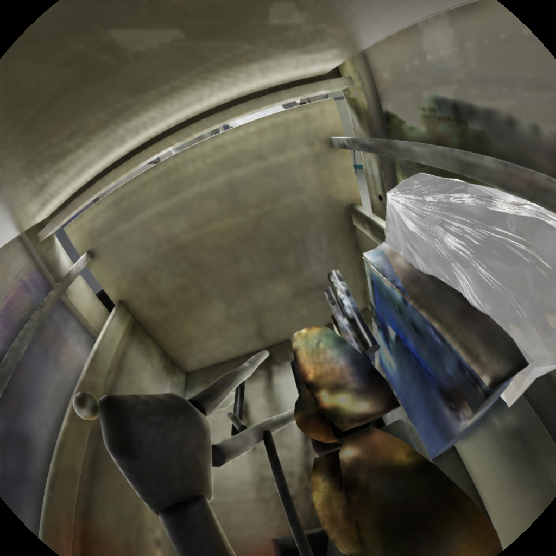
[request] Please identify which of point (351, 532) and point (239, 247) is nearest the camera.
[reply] Point (351, 532).
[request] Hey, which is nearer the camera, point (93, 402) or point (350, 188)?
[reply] Point (93, 402).
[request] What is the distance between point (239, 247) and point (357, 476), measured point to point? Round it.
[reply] About 24 centimetres.
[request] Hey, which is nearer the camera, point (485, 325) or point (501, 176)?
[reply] Point (501, 176).
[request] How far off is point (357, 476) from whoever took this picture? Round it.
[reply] About 9 centimetres.
